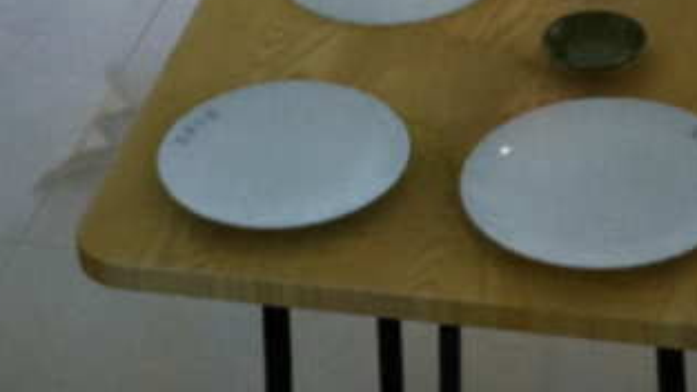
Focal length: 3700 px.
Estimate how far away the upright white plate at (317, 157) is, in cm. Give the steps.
True span ≈ 20.6 cm
Edges: (158, 154), (409, 154)
Apparent span = 409 - 158 = 251 px
Distance = focal length * true span / apparent span = 3700 * 20.6 / 251 = 303.7 cm
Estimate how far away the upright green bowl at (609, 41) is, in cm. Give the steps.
True span ≈ 8.9 cm
Edges: (541, 44), (645, 44)
Apparent span = 645 - 541 = 104 px
Distance = focal length * true span / apparent span = 3700 * 8.9 / 104 = 316.6 cm
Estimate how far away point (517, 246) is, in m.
2.90
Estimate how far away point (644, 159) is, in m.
3.02
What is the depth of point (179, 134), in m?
3.05
